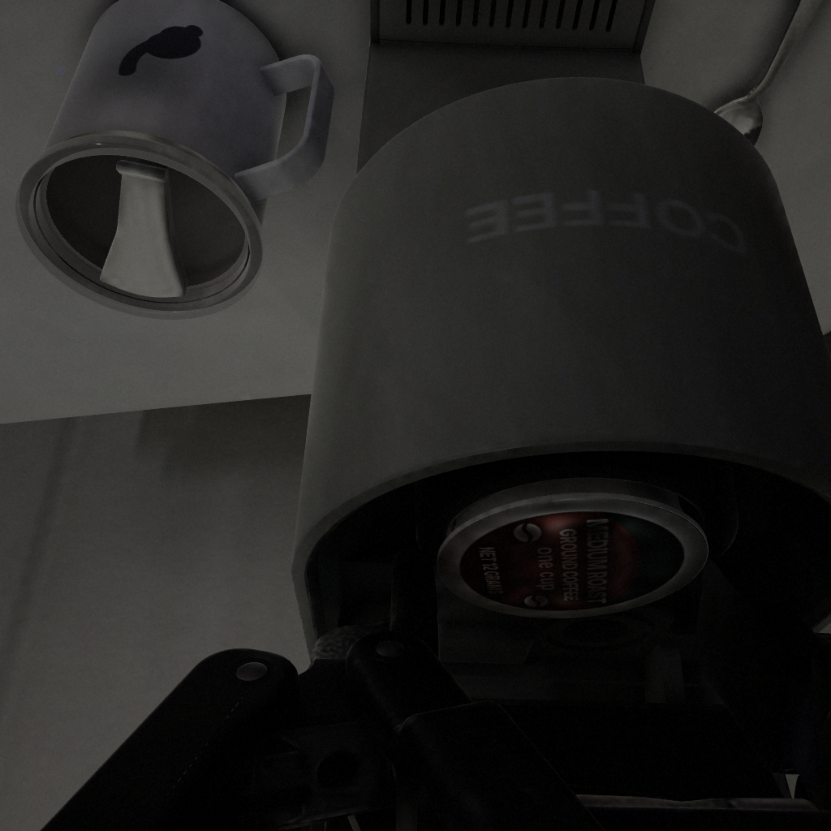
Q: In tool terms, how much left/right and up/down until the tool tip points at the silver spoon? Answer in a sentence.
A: The offset is 12.5 cm to the right and 11.2 cm up.
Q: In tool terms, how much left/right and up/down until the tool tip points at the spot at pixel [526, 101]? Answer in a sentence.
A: The offset is 0.8 cm to the left and 9.2 cm up.
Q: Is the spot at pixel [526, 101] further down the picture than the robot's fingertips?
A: No.
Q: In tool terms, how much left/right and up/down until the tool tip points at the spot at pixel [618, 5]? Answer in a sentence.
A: The offset is 4.9 cm to the right and 14.6 cm up.
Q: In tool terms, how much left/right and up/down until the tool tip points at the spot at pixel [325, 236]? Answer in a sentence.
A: The offset is 7.7 cm to the left and 5.6 cm up.
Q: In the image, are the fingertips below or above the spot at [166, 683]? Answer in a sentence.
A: In the image, the fingertips are above the spot at [166, 683].
